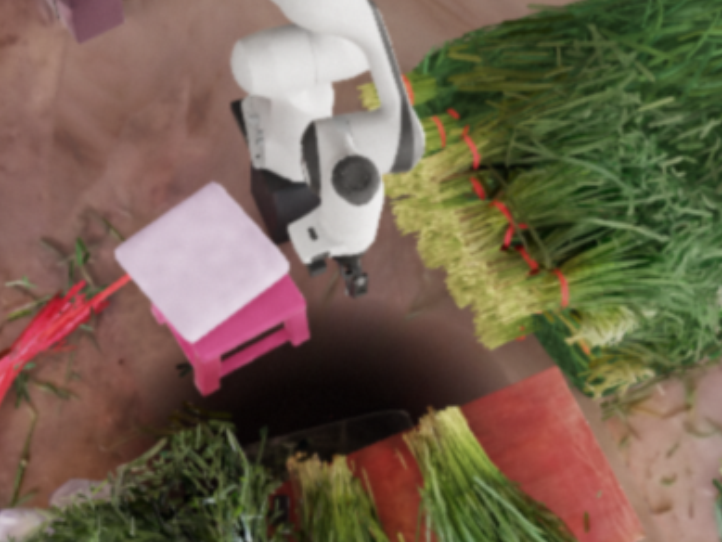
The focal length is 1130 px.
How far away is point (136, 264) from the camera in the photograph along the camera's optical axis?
214.3cm

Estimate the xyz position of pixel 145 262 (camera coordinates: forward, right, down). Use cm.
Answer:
(214.4, -40.1, -1.6)

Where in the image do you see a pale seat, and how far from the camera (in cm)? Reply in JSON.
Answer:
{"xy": [186, 264], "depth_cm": 214.8}

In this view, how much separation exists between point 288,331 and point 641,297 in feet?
2.319

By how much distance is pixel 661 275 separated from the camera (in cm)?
212.4

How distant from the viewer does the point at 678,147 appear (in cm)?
210.0

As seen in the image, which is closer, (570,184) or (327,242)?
(327,242)

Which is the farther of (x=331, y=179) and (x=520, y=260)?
(x=520, y=260)

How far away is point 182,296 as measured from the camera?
2.123m

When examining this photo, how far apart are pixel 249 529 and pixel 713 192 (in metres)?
1.050

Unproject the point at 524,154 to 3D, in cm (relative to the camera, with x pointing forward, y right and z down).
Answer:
(218.2, 31.9, -22.7)

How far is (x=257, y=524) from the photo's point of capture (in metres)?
1.702

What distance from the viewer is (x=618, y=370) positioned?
230.0 cm

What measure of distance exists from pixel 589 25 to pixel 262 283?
796 millimetres

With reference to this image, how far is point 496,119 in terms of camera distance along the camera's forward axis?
2.142 meters

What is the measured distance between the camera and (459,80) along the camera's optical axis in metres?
2.128

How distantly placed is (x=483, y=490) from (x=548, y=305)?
37.7cm

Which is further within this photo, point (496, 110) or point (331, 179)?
point (496, 110)
